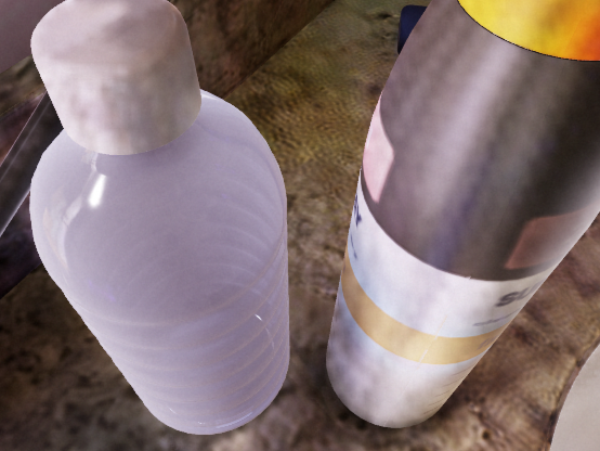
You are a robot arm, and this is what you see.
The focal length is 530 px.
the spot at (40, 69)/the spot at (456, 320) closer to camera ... The spot at (40, 69)
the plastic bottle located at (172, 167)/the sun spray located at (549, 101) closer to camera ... The sun spray
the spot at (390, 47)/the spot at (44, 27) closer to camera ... The spot at (44, 27)
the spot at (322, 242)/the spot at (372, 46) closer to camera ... The spot at (322, 242)
